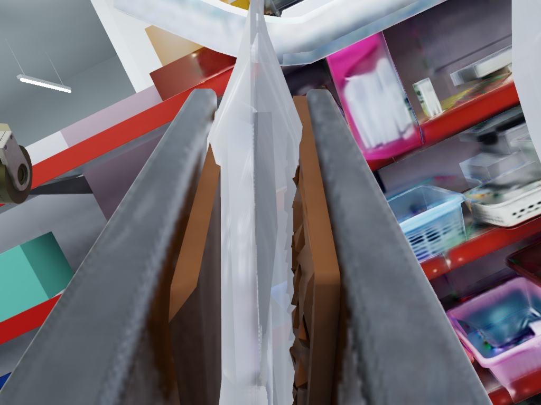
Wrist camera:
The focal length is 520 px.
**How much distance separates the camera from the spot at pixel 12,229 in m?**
1.796 meters.

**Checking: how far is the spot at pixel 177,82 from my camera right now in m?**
1.386 meters.

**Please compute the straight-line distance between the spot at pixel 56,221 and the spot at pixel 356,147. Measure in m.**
1.888 meters.

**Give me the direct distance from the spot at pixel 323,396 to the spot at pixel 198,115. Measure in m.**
0.040 meters.

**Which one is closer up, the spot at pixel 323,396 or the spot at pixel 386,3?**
The spot at pixel 323,396.

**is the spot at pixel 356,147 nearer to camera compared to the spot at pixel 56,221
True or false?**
True.

